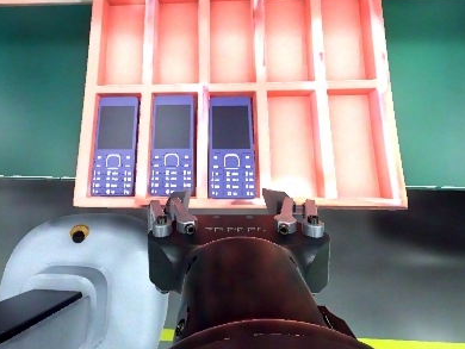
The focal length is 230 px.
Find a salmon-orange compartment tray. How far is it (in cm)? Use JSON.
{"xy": [322, 150], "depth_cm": 27.4}
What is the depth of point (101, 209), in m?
1.04
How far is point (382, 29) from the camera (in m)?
0.29
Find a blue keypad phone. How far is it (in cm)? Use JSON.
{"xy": [225, 123], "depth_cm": 28.8}
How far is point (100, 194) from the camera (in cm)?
28.4
